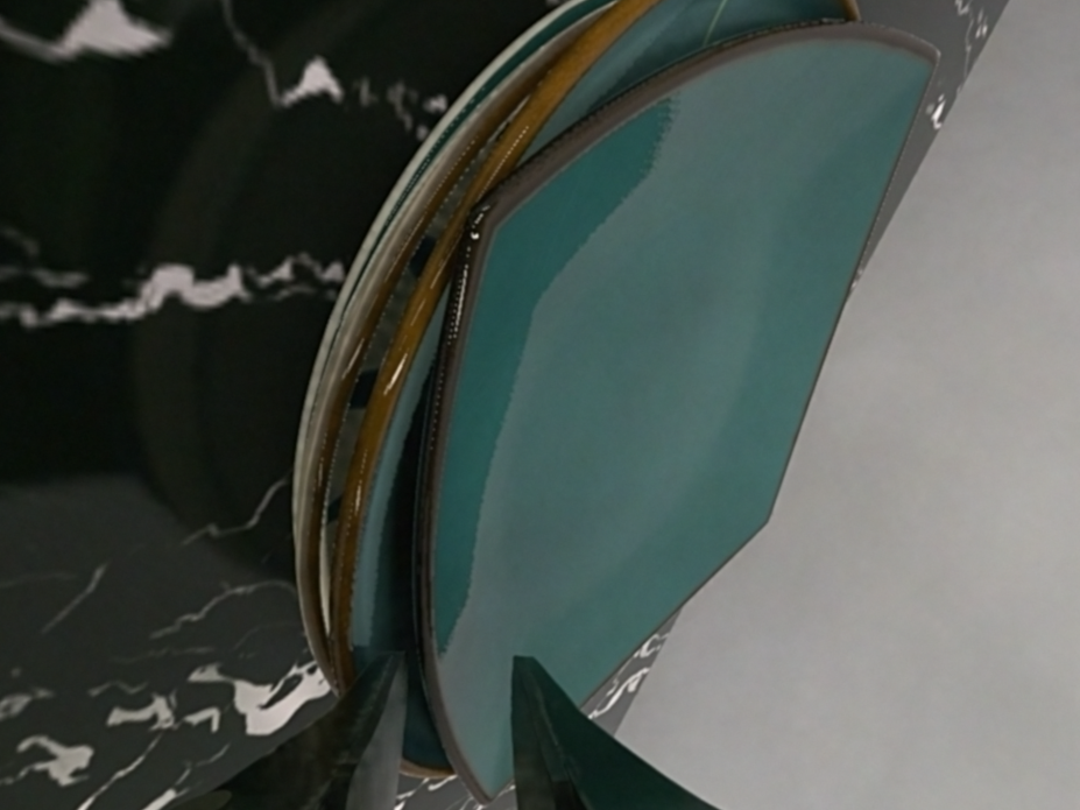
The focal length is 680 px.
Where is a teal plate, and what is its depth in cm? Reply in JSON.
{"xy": [544, 425], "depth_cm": 15.3}
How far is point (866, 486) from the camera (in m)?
0.42
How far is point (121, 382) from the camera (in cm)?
12.4
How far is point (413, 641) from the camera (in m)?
0.16
